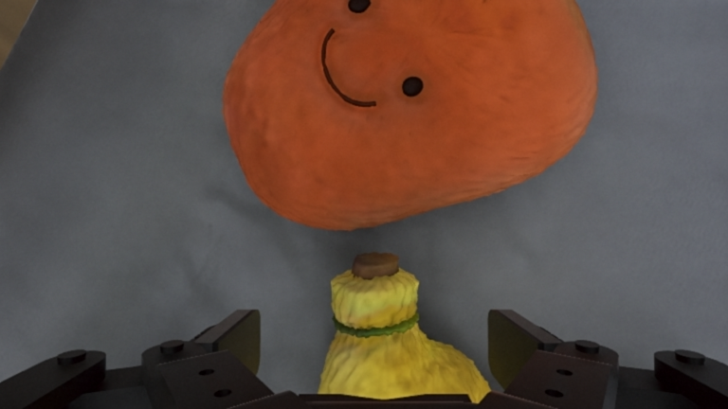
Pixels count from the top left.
- Out of the point at <669, 405> and the point at <389, 198>, which is closer in?
A) the point at <389, 198>
B) the point at <669, 405>
- B
- how about the point at <62, 210>, is it farther than 0.1 meters from the camera
A) Yes
B) No
- A
- Does the gap between the lens and the point at <633, 91> exceed 0.2 meters?
A) No
B) Yes
- B
- I'd like the distance from the camera to the point at <157, 246>.
A) 1.172 meters
B) 0.544 meters
C) 0.117 meters
D) 0.253 meters
- D
